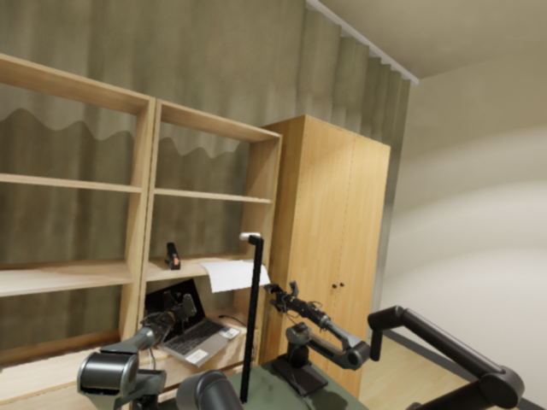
* **lens-to-spot at pixel (122, 8) distance:** 119.3cm
* **foreground pick, the spot at pixel (149, 19) vs the spot at pixel (66, 137):** the spot at pixel (66, 137)
* **spatial distance the white paper located at (243, 274) to the black stapler located at (171, 264):** 32.3cm
* **distance between the spot at pixel (4, 30) and the spot at pixel (66, 137):** 43.8cm
* **range to the black stapler located at (171, 264):** 108.6cm
* **point-to-point distance the spot at pixel (149, 115)–the spot at pixel (149, 19):** 75.0cm
* **the white paper located at (243, 274) distance to camera:** 119.0cm
